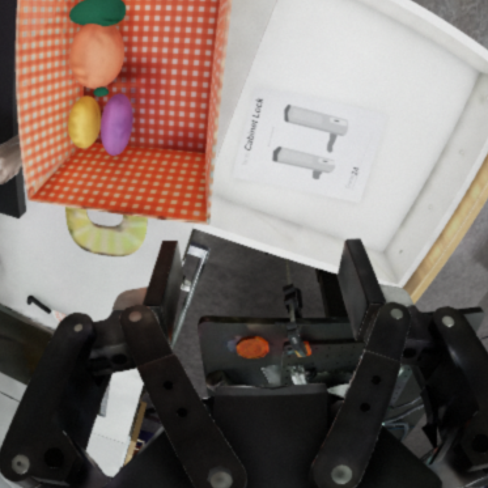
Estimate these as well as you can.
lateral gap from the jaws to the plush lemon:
167 millimetres to the left
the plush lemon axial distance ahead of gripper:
180 millimetres
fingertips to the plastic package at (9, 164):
283 millimetres
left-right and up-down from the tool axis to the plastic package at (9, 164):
242 millimetres to the left / 20 millimetres down
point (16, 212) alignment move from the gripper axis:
315 millimetres to the left / 119 millimetres down
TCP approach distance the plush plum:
172 millimetres
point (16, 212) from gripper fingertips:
395 millimetres
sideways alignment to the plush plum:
134 millimetres to the left
